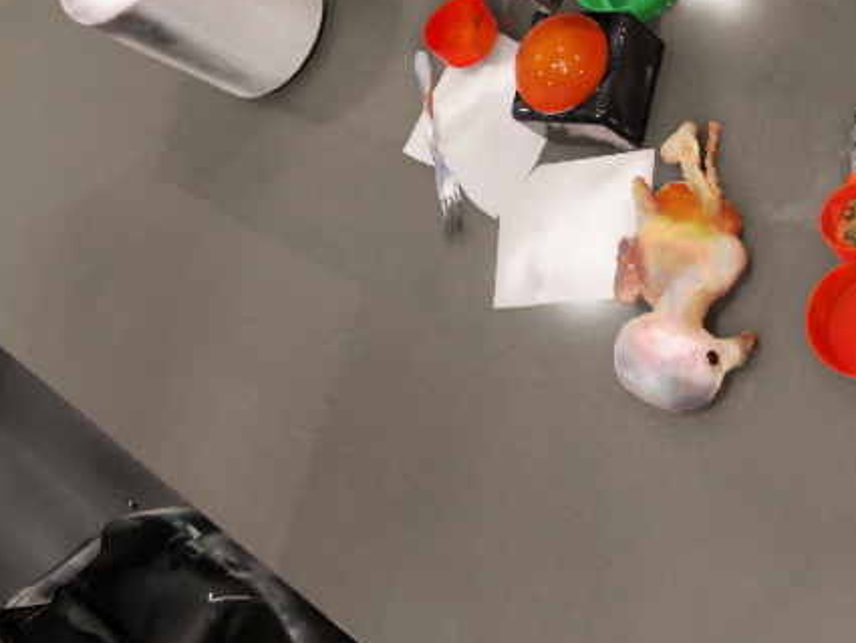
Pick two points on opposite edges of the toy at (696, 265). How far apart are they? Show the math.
True size ≈ 10.7 cm
Endpoints: (616, 267), (747, 264)
Apparent size = √((747 - 616)² + (267 - 264)²) = 131 px
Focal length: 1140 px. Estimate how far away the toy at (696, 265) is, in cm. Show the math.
Depth = focal length × true size / apparent size = 1140 × 10.7 / 131 = 93.1 cm
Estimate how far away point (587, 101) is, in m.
0.968
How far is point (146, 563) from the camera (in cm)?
120.6
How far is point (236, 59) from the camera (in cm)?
121.8
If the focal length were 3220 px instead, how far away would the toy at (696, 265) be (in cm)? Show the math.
Depth = focal length × true size / apparent size = 3220 × 10.7 / 131 = 263.0 cm
